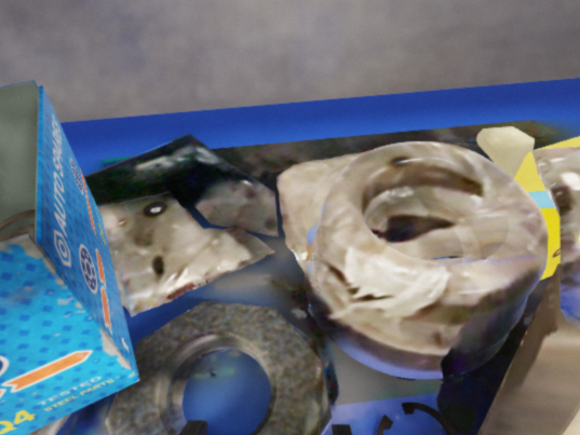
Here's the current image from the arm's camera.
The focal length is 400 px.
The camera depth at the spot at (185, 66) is 0.49 m.
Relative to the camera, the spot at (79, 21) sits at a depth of 0.44 m.
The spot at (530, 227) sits 0.22 m from the camera.
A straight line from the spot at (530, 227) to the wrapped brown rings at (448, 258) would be 0.06 m long.
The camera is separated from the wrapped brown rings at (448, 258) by 0.27 m.
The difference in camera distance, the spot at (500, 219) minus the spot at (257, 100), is -0.31 m.
